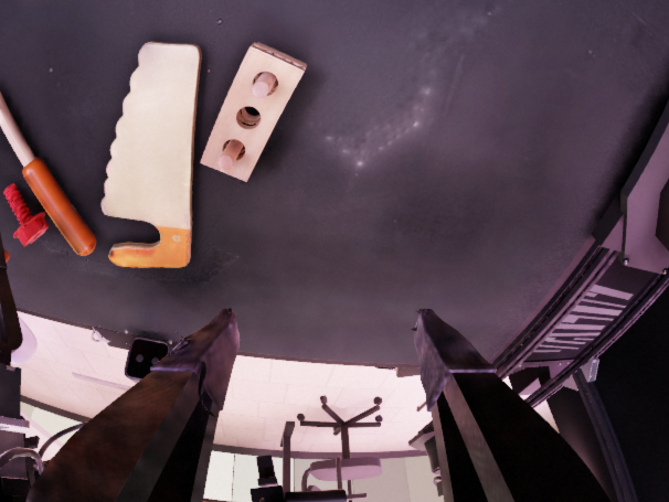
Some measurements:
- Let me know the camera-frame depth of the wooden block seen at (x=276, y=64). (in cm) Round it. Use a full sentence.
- Looking through the camera, the wooden block seen at (x=276, y=64) is about 14 centimeters away.
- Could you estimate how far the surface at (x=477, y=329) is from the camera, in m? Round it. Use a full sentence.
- The estimated depth of the surface at (x=477, y=329) from the camera is 0.34 meters.
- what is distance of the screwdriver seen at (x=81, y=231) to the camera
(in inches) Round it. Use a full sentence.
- The distance from the camera to the screwdriver seen at (x=81, y=231) is 8 inches.
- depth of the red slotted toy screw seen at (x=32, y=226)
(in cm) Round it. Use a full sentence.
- The estimated depth of the red slotted toy screw seen at (x=32, y=226) from the camera is 19 centimeters.
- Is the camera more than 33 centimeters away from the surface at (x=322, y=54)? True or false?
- false
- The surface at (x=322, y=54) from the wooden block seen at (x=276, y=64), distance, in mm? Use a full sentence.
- Going straight from the surface at (x=322, y=54) to the wooden block seen at (x=276, y=64) covers 33 millimeters.
